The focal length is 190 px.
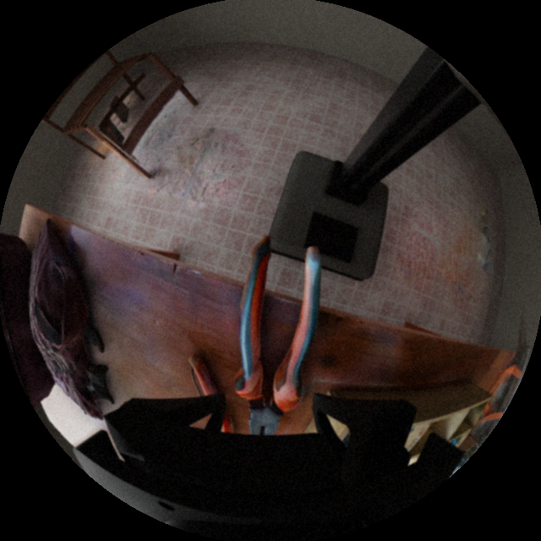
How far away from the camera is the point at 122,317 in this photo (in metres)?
0.142

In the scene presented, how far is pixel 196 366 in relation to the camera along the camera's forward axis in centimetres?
13.1

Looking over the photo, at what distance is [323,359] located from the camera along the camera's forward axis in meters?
0.144

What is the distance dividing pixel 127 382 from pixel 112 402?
0.063 metres

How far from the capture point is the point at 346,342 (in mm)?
143

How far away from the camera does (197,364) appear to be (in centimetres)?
13.2

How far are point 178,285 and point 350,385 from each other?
178 millimetres

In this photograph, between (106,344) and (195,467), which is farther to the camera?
(106,344)

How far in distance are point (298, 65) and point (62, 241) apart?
186.7cm

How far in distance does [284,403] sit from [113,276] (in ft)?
0.631

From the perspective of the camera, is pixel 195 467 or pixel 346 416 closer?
pixel 195 467

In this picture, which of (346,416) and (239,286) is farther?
(239,286)

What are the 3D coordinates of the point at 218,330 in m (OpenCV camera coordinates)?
(-0.042, 0.049, 0.143)

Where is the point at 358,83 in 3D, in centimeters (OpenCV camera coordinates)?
(72.7, -154.2, 87.6)

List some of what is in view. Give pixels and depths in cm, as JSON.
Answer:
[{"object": "purple fabric rucksack", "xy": [60, 283], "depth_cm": 10.7}, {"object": "pliers", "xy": [288, 386], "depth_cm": 11.9}, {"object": "pruning shears", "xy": [204, 383], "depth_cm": 13.0}, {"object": "wooden chair", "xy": [170, 88], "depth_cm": 64.3}]

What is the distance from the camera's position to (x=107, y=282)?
0.465 feet

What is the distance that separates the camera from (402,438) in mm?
38

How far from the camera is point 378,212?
0.700m
